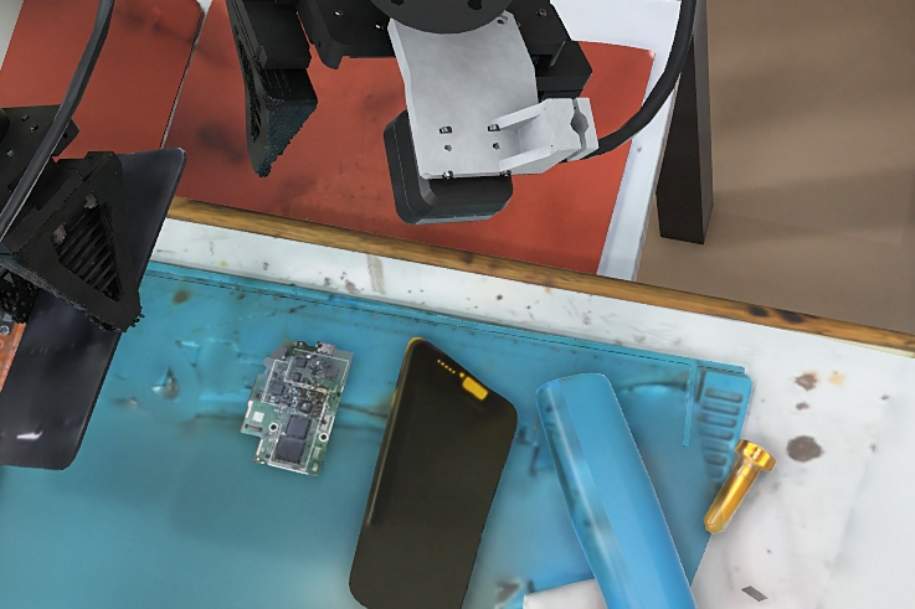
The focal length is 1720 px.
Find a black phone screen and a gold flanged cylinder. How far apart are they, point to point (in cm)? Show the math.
Black phone screen: at (442, 453), depth ≈ 82.9 cm
Gold flanged cylinder: at (723, 515), depth ≈ 78.1 cm
Gap in the image plane ≈ 12.5 cm
Depth gap = 82.9 - 78.1 = 4.8 cm
Total distance = sqrt(gap in the image plane^2 + depth gap^2) = sqrt(12.5^2 + 4.8^2) = 13.4 cm
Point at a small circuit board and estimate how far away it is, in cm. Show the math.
Position in the image: (299, 375)
Edges: (274, 466), (310, 346)
Apparent span = sqrt((310 - 274)^2 + (466 - 346)^2) = 125 px
Actual span ≈ 6.4 cm
Depth = focal length * actual span / apparent span = 1720 * 6.4 / 125 = 88.1 cm
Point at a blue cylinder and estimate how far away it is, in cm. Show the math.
Position in the image: (622, 500)
Edges: (589, 564), (670, 534)
Apparent span = sqrt((670 - 589)^2 + (564 - 534)^2) = 86 px
Actual span ≈ 3.8 cm
Depth = focal length * actual span / apparent span = 1720 * 3.8 / 86 = 76.0 cm
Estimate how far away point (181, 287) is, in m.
0.900
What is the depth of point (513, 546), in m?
0.809
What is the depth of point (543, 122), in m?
0.621
